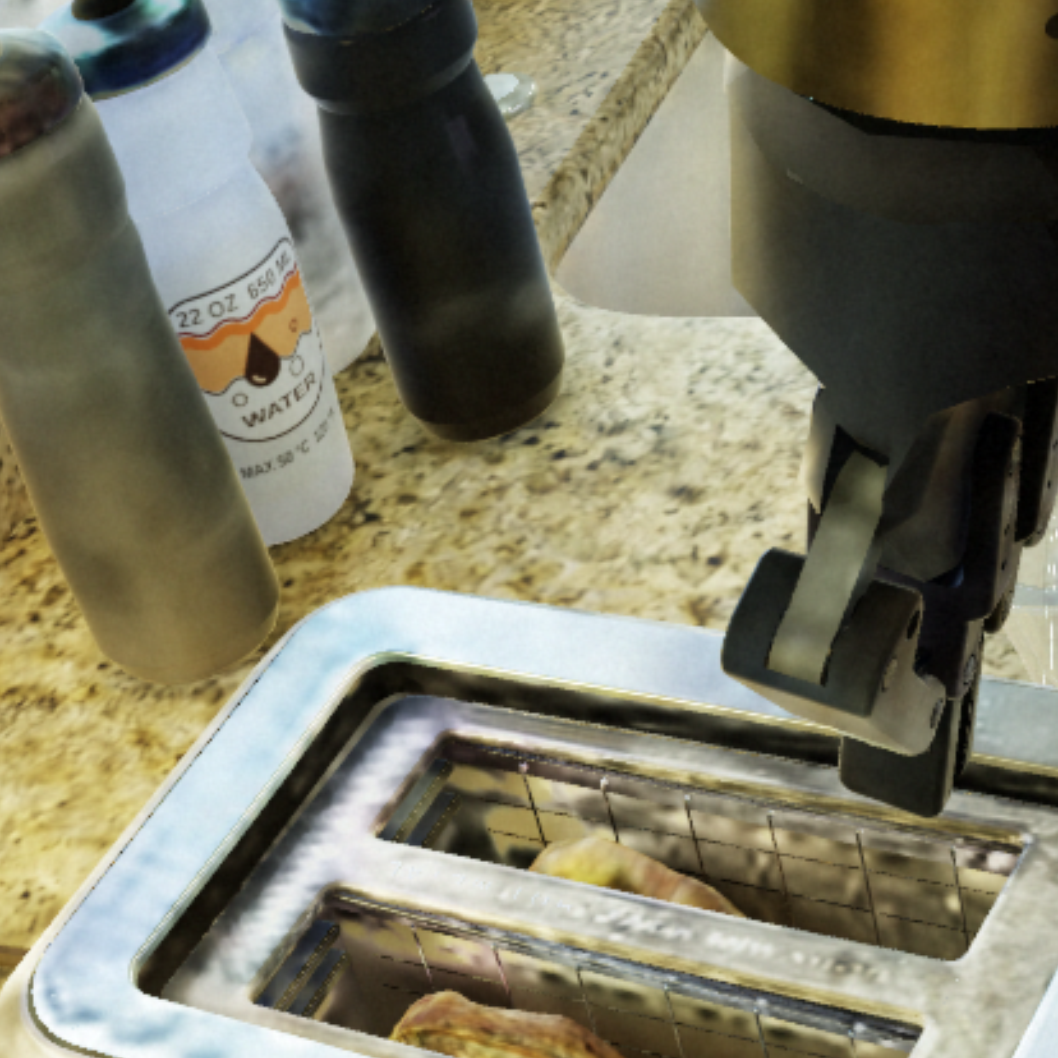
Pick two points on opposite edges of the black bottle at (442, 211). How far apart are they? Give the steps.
Actual size ≈ 7.2 cm
Edges: (345, 240), (525, 187)
Apparent size = √((525 - 345)² + (240 - 187)²) = 188 px
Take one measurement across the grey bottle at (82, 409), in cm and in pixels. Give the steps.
Actual size ≈ 7.0 cm
Edges: (7, 439), (191, 366)
Apparent size = √((191 - 7)² + (439 - 366)²) = 198 px
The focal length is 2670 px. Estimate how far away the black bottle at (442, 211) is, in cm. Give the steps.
Distance from the camera = focal length × actual size / apparent size = 2670 × 7.2 / 188 = 102.3 cm
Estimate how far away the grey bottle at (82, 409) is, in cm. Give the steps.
Distance from the camera = focal length × actual size / apparent size = 2670 × 7.0 / 198 = 94.4 cm
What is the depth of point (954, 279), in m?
0.393
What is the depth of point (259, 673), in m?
0.649
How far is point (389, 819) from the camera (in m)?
0.620
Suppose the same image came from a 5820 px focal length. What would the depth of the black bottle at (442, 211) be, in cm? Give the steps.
Distance from the camera = focal length × actual size / apparent size = 5820 × 7.2 / 188 = 222.9 cm
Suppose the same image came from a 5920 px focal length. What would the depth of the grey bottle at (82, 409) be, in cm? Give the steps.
Distance from the camera = focal length × actual size / apparent size = 5920 × 7.0 / 198 = 209.3 cm
